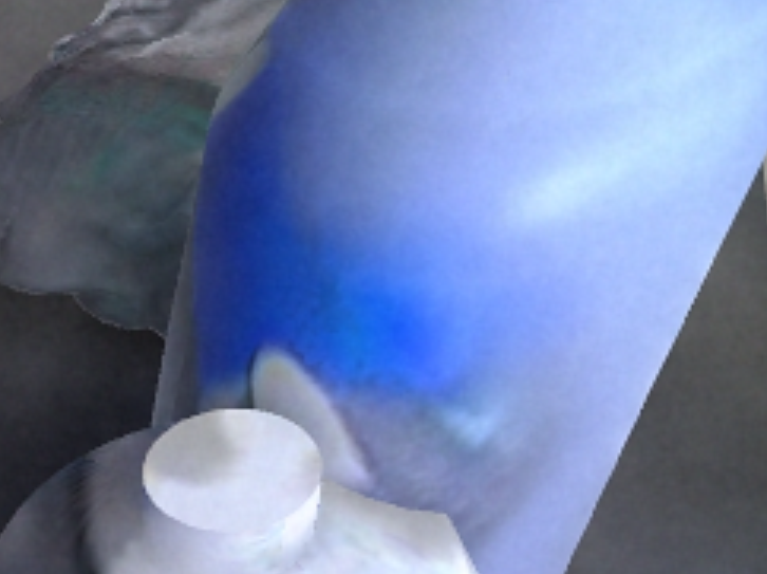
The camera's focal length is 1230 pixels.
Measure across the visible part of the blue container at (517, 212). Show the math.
Real size ≈ 21.4 cm
Edge pixels: (228, 72), (694, 298)
Size in the image = sqrt((694 - 228)^2 + (298 - 72)^2) = 518 px
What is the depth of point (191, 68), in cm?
94.8
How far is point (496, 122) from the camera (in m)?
0.398
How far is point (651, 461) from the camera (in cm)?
79.9
